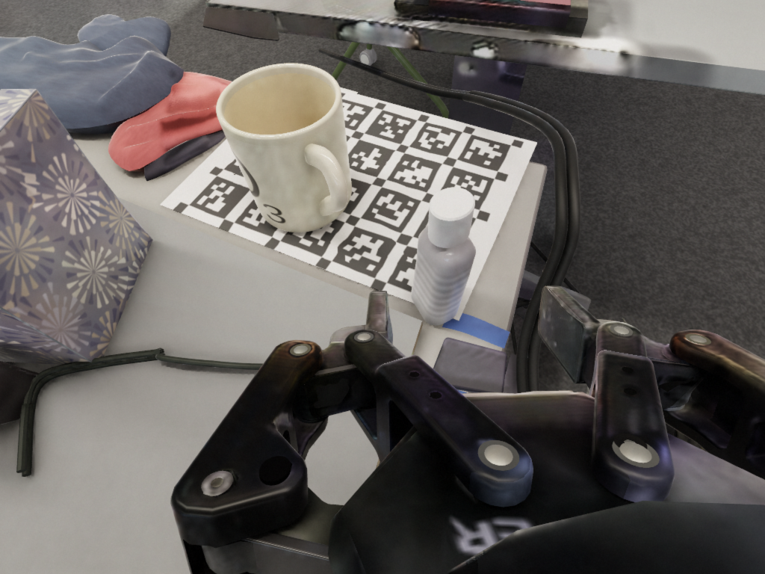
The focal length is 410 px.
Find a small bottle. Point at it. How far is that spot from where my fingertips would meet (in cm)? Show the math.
Where the fingertips would meet: at (459, 305), depth ≈ 17.4 cm
Small bottle: at (444, 282), depth ≈ 24.1 cm
Ahead = object depth − fingertip depth = 24.1 − 17.4 = 6.7 cm
Right of the fingertips ≈ 0.4 cm
Down from the fingertips ≈ -1.1 cm
Total distance = √(ahead² + right² + down²) = √(6.7² + 0.4² + (-1.1)²) = 6.8 cm
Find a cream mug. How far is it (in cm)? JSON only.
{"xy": [301, 114], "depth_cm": 33.6}
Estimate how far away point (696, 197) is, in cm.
131.6
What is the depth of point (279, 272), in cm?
31.2
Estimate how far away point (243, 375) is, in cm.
26.9
